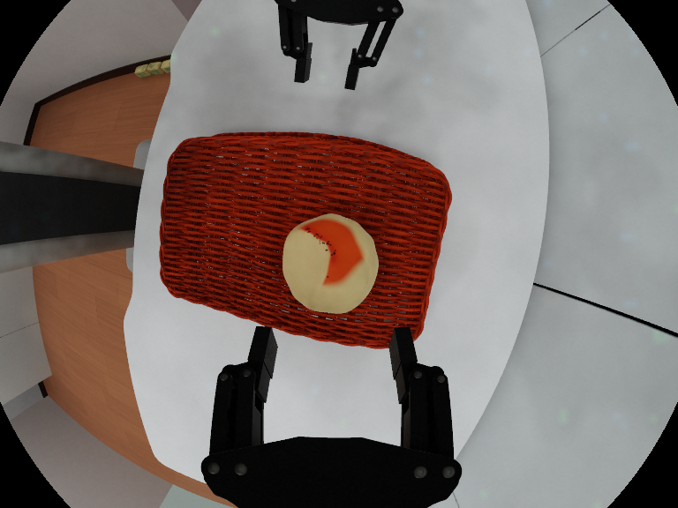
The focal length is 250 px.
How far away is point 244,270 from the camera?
0.180 m

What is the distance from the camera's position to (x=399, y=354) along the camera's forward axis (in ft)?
0.338

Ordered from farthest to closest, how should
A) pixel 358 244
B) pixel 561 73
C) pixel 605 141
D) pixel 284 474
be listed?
pixel 561 73 → pixel 605 141 → pixel 358 244 → pixel 284 474

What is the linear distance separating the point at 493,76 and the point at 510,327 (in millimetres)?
353

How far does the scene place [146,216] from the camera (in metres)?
0.268

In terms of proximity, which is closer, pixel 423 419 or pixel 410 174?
pixel 423 419

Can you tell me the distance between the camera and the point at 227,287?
7.32 inches

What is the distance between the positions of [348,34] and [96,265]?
1675 mm

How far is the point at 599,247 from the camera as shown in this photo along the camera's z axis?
0.173 meters

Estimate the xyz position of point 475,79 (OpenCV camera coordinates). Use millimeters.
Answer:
(182, -233, 250)

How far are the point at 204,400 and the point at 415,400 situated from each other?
0.351 metres

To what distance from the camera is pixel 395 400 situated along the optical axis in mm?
296

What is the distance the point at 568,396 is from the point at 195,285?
393 millimetres

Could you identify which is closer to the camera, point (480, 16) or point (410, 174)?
point (410, 174)

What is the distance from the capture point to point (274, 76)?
251 mm

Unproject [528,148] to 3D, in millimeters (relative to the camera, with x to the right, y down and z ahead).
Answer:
(258, -144, 260)

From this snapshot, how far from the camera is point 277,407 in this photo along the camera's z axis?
29.6 centimetres
